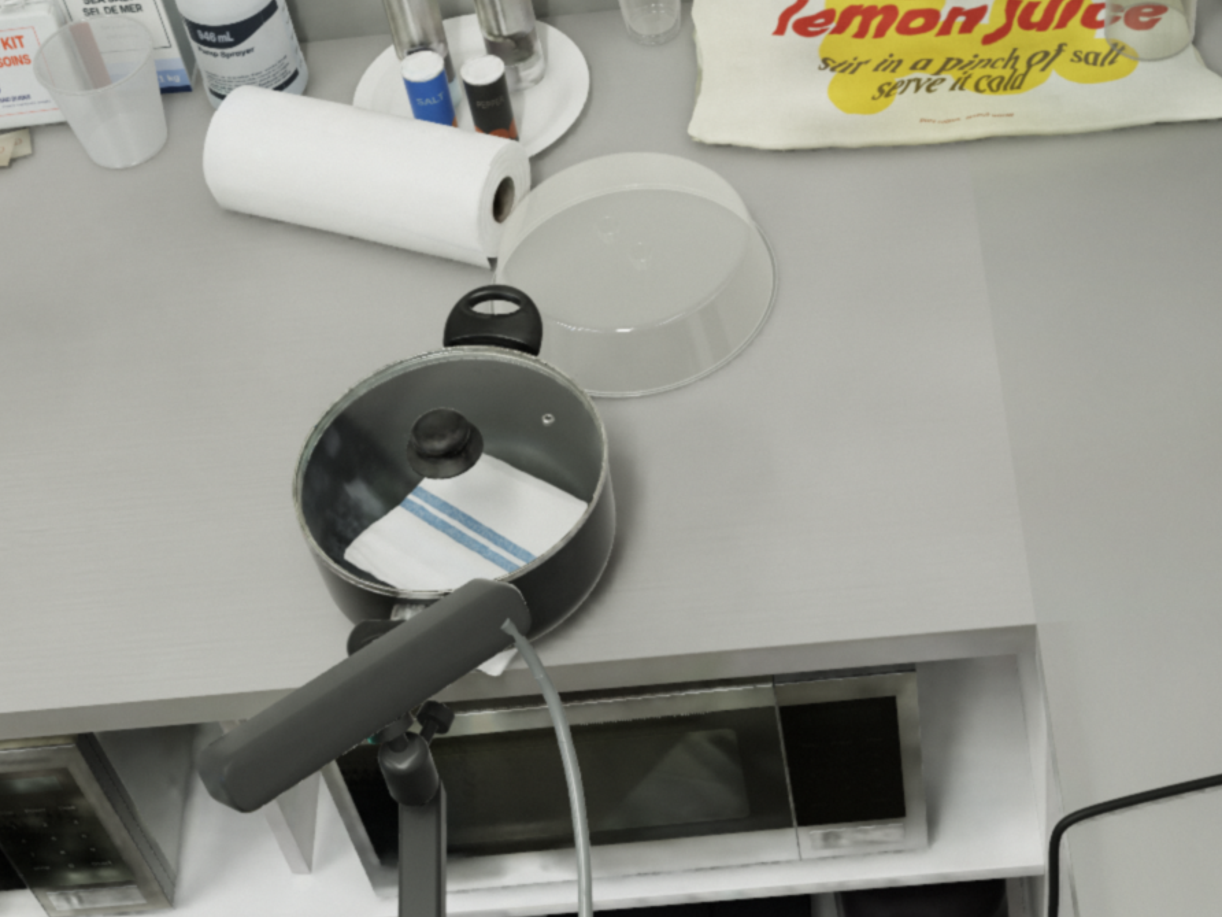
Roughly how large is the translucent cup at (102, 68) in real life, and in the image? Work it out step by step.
True size ≈ 14.4 cm
Opposite edges: (70, 22), (159, 150)
Apparent size = √((159 - 70)² + (150 - 22)²) = 156 px
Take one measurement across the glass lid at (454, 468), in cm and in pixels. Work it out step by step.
True size ≈ 24.5 cm
Opposite edges: (294, 508), (605, 432)
Apparent size = √((605 - 294)² + (508 - 432)²) = 320 px
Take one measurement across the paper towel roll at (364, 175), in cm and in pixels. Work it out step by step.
True size ≈ 11.6 cm
Opposite edges: (352, 235), (379, 111)
Apparent size = √((379 - 352)² + (235 - 111)²) = 127 px
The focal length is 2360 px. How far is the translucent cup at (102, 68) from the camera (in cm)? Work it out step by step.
Distance from the camera = focal length · true size / apparent size = 2360 · 14.4 / 156 = 217.8 cm
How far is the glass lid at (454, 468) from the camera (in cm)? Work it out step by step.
Distance from the camera = focal length · true size / apparent size = 2360 · 24.5 / 320 = 180.7 cm
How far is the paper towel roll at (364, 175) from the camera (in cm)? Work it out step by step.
Distance from the camera = focal length · true size / apparent size = 2360 · 11.6 / 127 = 215.6 cm
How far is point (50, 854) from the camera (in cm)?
212.2
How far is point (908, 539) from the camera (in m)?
1.874
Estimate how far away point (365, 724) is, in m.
1.110
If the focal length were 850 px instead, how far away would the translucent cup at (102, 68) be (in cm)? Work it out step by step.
Distance from the camera = focal length · true size / apparent size = 850 · 14.4 / 156 = 78.5 cm
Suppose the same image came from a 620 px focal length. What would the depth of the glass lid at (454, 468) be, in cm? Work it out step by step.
Distance from the camera = focal length · true size / apparent size = 620 · 24.5 / 320 = 47.5 cm
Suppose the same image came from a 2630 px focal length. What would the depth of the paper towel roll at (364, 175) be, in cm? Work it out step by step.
Distance from the camera = focal length · true size / apparent size = 2630 · 11.6 / 127 = 240.2 cm
